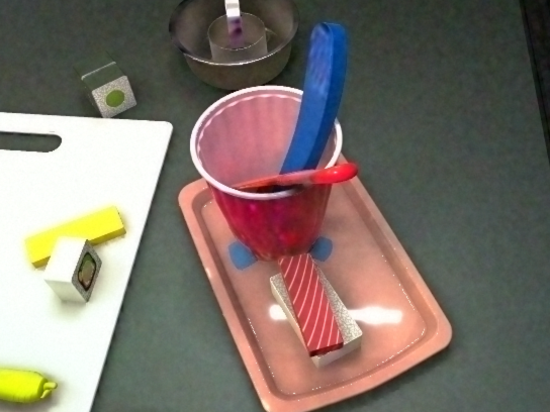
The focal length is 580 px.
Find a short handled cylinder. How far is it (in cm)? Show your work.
Location: (240, 29)
Endpoints: (208, 30), (260, 20)
Span in pixels = sqrt((260 - 208)**2 + (30 - 20)**2) = 53 px
Physical span ~ 5.2 cm
Distance from the camera = focal length * physical span / span in pixels = 580 * 5.2 / 53 = 56.9 cm
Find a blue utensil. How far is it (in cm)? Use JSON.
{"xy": [328, 97], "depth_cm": 36.7}
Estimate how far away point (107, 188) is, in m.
0.498
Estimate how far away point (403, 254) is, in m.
0.446
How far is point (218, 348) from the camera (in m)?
0.424
